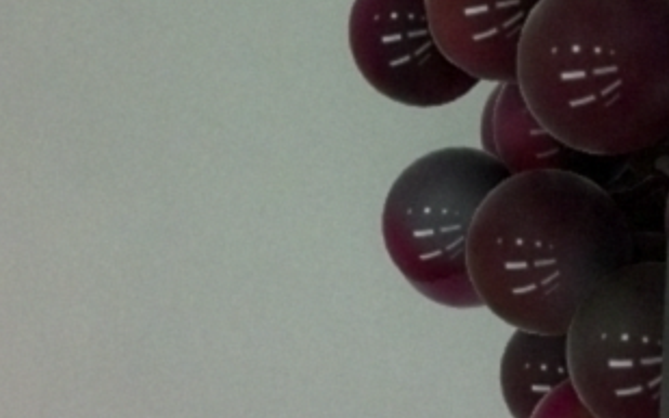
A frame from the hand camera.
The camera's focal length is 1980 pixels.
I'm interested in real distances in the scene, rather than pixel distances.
- Q: distance between pixel (182, 11) and pixel (512, 289)?
- Straight line: 0.165 meters.
- Which lies at a shorter distance from the camera: pixel (626, 369) or pixel (109, 252)?
- It's pixel (626, 369).
- is pixel (182, 11) further away than 0.9 meters from cam
- No
- Relative to the camera, is pixel (14, 98) nearer than pixel (351, 183)?
- No
- How much depth separates pixel (512, 289) from pixel (338, 408)?
- About 0.148 meters.
- Next, the distance between pixel (351, 183) and pixel (109, 252).
- That's roughly 0.086 meters.
